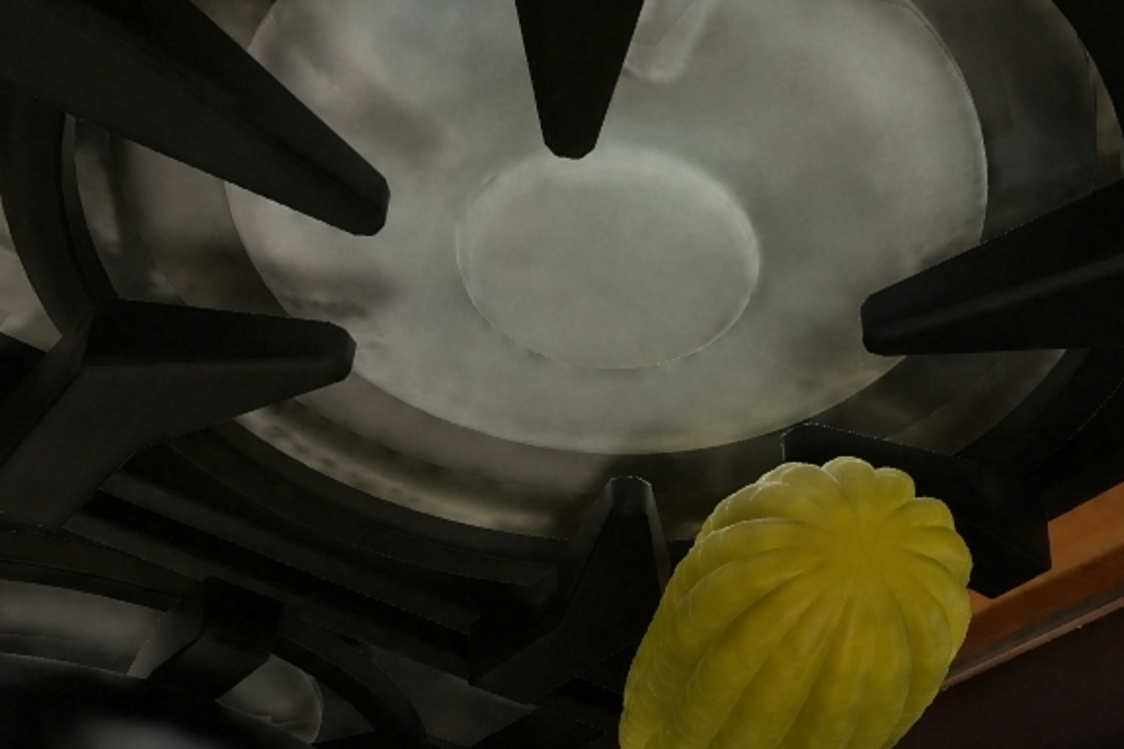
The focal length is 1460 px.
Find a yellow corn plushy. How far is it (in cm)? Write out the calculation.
Pixel: (722, 697)
Edges: (665, 589), (920, 717)
Size in pixels = √((920 - 665)² + (717 - 589)²) = 285 px
Real size ≈ 2.9 cm
Distance from the camera = focal length × real size / size in pixels = 1460 × 2.9 / 285 = 14.9 cm
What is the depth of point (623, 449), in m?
0.183
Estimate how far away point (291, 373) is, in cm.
14.6
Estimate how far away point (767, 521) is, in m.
0.137
